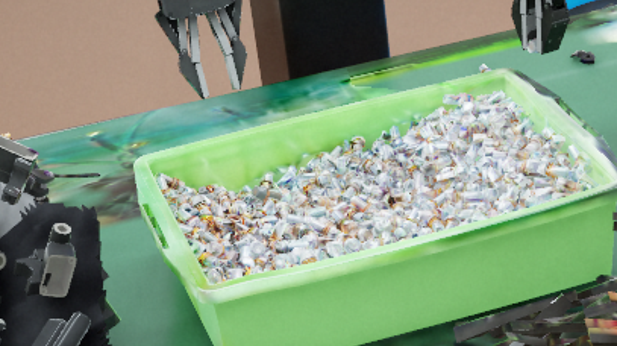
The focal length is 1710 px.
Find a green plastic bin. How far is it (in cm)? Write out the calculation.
Position in the image: (484, 255)
Opposite edges: (173, 271), (613, 152)
Span in pixels = √((613 - 173)² + (271 - 152)²) = 456 px
True span ≈ 43.8 cm
Distance = focal length · true span / span in pixels = 1710 · 43.8 / 456 = 164.2 cm
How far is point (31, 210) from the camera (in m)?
1.634
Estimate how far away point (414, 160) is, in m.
1.736
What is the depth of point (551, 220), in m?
1.578
